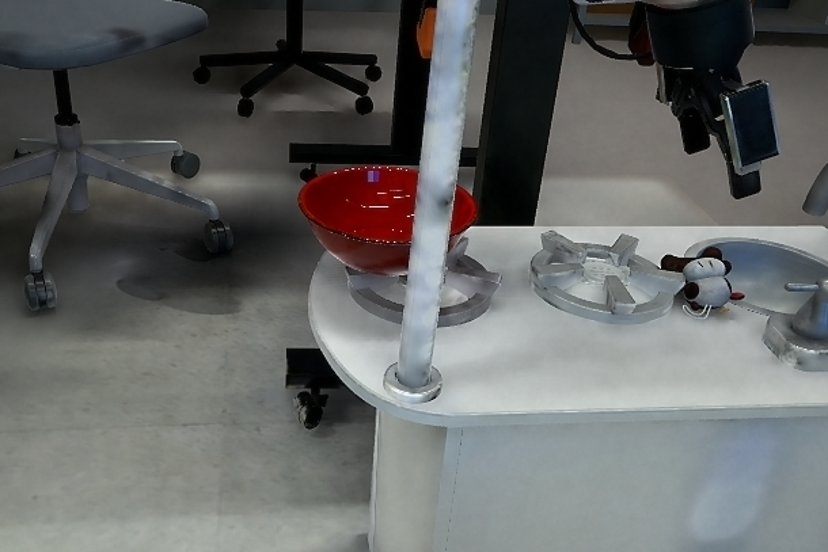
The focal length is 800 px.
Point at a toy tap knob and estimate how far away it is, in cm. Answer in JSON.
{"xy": [820, 308], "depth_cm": 64.6}
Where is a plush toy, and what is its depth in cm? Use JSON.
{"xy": [711, 271], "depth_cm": 71.3}
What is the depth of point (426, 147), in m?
0.51
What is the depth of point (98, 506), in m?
1.05
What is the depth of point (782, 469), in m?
0.65
